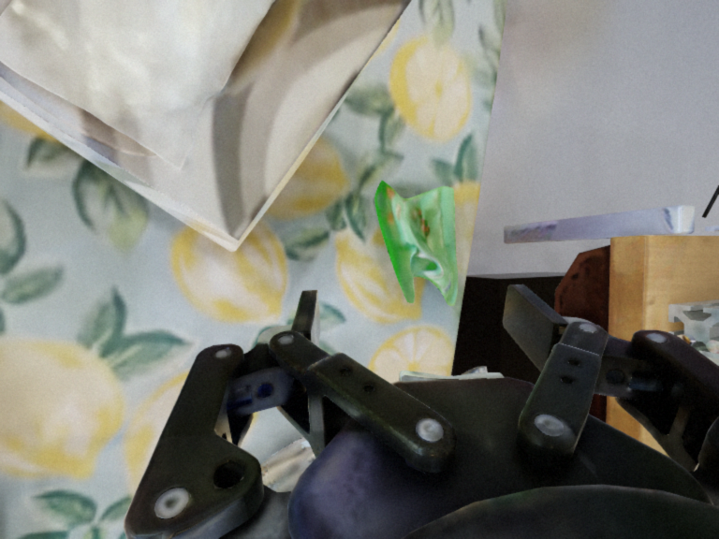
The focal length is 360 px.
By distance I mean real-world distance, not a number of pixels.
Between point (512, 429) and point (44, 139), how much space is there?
0.842ft

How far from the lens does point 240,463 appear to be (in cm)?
7.3

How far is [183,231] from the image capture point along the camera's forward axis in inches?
8.61

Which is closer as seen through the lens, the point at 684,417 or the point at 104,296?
the point at 684,417

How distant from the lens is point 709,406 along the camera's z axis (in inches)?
3.56

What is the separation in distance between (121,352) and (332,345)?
0.423 ft

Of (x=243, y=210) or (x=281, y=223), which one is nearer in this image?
(x=243, y=210)

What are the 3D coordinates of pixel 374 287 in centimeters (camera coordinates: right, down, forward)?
(1.1, 1.4, 26.7)

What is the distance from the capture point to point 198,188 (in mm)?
104

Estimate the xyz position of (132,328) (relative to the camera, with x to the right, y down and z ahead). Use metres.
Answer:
(-0.133, 0.035, 0.210)

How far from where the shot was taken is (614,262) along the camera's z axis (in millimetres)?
312

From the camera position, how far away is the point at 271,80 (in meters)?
0.111

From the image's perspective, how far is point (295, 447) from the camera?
0.241 meters

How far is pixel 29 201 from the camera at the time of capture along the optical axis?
0.192 m

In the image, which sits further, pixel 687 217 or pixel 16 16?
pixel 687 217

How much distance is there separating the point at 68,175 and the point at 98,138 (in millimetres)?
137

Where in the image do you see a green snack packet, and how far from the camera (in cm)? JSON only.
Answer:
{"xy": [426, 250], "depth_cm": 24.7}

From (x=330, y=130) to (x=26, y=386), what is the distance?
23.3 centimetres
